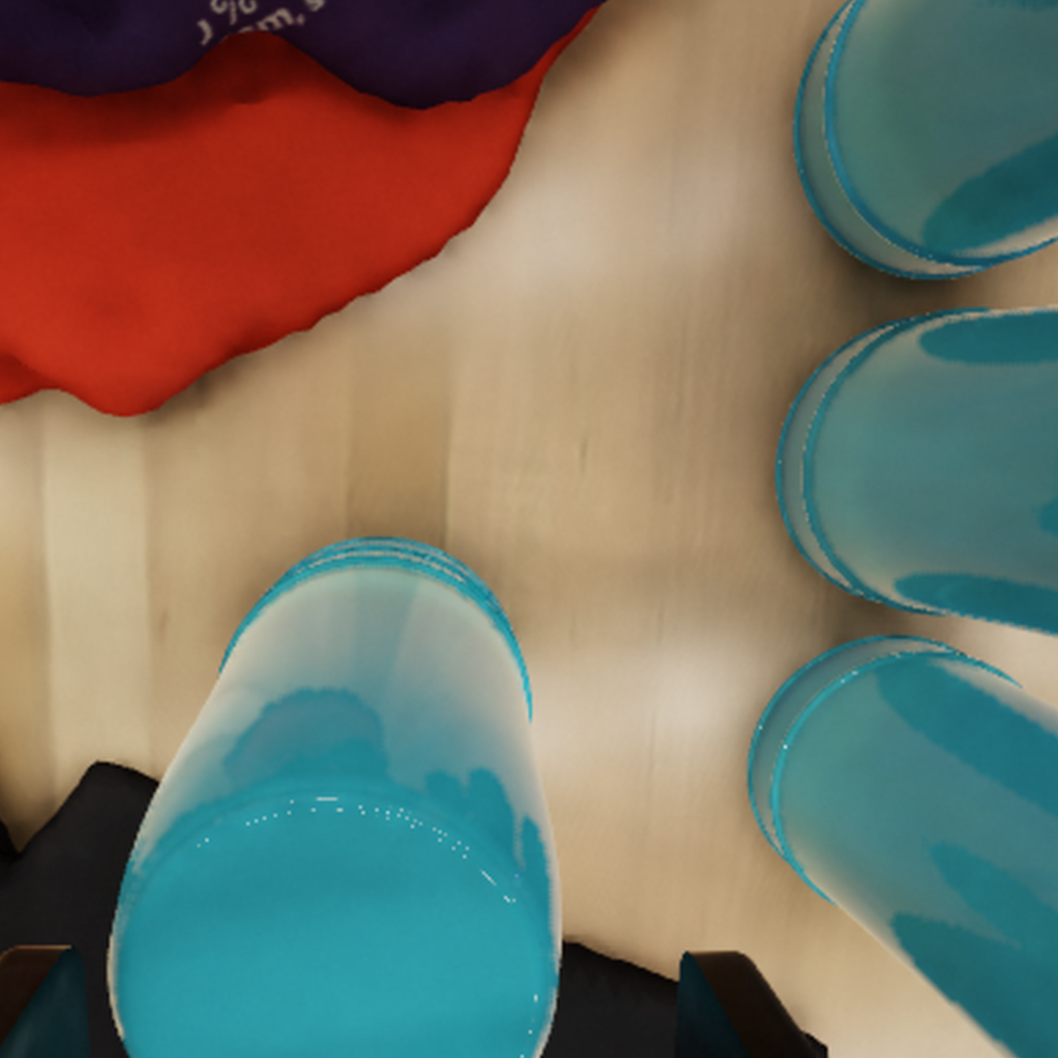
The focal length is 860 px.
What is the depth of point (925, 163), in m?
0.171
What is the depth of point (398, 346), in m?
0.215
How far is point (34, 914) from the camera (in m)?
0.219
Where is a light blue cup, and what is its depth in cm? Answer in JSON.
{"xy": [382, 842], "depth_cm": 9.4}
